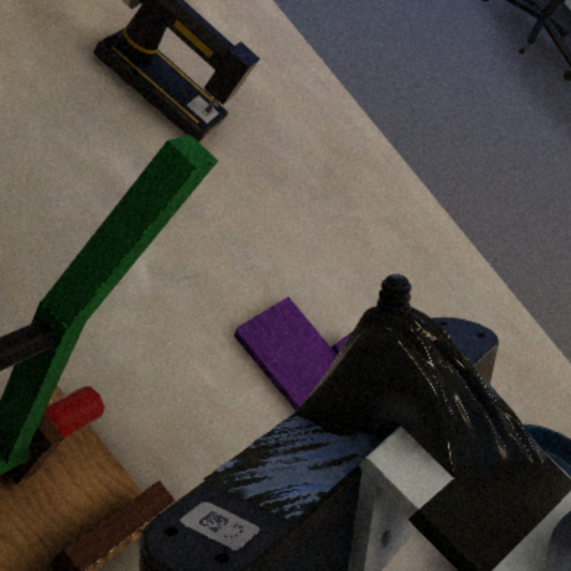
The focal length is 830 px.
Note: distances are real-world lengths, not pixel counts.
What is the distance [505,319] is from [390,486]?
645 mm

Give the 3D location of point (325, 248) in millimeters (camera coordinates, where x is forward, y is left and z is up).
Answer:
(710, -34, 31)

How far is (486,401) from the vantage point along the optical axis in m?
0.224

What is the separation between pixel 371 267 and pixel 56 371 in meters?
0.423

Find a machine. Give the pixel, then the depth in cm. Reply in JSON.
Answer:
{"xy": [141, 72], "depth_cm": 68.1}

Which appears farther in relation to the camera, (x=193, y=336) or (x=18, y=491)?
(x=193, y=336)

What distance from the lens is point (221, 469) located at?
206 millimetres

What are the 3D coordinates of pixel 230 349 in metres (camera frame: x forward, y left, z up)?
(0.569, 0.038, -0.044)

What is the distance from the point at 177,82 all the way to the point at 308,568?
1.850ft

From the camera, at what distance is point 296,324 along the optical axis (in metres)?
0.610

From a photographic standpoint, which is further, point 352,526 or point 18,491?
point 18,491

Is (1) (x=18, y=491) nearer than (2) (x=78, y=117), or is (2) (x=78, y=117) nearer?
(1) (x=18, y=491)

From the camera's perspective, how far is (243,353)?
574mm

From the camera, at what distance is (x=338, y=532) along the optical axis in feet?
0.687

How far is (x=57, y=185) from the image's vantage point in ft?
1.868

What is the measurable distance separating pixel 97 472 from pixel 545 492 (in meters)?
0.278

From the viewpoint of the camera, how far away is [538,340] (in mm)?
831

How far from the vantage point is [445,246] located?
83.5 centimetres
